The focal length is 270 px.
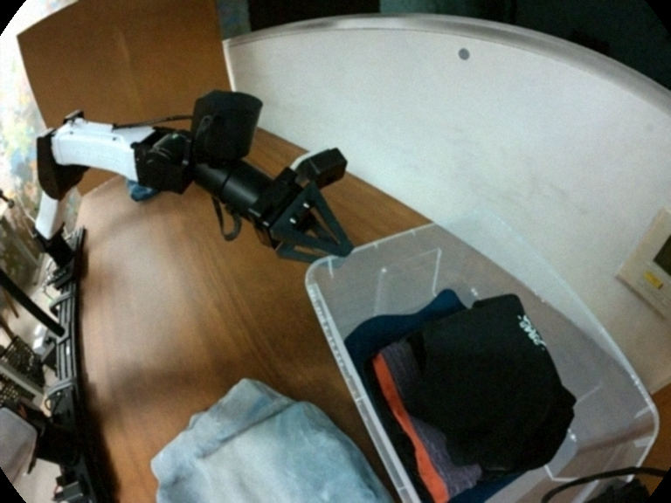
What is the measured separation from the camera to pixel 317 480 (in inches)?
7.89

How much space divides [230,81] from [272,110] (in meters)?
0.371

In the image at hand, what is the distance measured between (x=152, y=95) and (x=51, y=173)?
808mm

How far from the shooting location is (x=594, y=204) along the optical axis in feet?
0.814

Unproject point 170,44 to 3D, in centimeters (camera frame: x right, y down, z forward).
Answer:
(-64.0, -80.6, 71.5)

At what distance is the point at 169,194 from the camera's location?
693 mm

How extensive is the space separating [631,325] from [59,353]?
101.2 cm

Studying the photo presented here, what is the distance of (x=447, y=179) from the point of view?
1.487ft

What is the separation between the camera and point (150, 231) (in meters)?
0.576

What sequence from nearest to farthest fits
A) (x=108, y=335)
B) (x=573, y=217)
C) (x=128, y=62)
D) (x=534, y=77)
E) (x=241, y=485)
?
(x=241, y=485) < (x=534, y=77) < (x=573, y=217) < (x=108, y=335) < (x=128, y=62)

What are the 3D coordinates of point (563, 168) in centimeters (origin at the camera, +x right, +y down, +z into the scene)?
(30.7, -11.1, 26.8)

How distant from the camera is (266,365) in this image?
0.347 meters

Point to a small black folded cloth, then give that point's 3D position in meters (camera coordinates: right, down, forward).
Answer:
(470, 361), at (0.134, 0.110, 0.236)

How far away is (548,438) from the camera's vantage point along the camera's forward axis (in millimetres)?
185

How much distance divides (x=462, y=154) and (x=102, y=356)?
2.360 feet

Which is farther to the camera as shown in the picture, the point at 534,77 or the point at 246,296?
the point at 246,296

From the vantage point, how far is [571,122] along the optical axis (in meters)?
0.227

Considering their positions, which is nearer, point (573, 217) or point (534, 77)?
point (534, 77)
